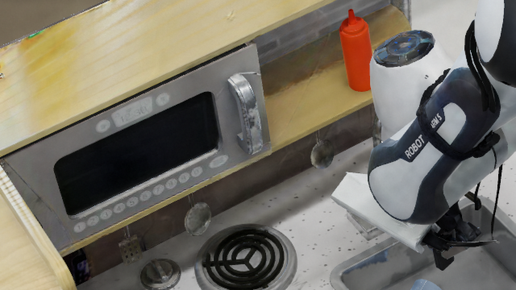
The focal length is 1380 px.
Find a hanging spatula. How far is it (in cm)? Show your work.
Location: (131, 238)
Opposite edges: (119, 247), (138, 242)
Apparent size = √((138 − 119)² + (247 − 242)²) = 20 px
Actual size ≈ 2.6 cm
Depth = focal length × actual size ÷ apparent size = 1380 × 2.6 ÷ 20 = 179.4 cm
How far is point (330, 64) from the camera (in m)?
1.713
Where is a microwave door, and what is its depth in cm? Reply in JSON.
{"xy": [198, 126], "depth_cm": 155.1}
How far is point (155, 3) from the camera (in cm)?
155.5
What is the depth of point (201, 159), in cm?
157.4
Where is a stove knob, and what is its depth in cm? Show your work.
Location: (158, 267)
Opposite edges: (147, 269), (172, 275)
Apparent size = √((172 − 147)² + (275 − 269)²) = 26 px
Actual size ≈ 3.5 cm
Depth = focal length × actual size ÷ apparent size = 1380 × 3.5 ÷ 26 = 185.8 cm
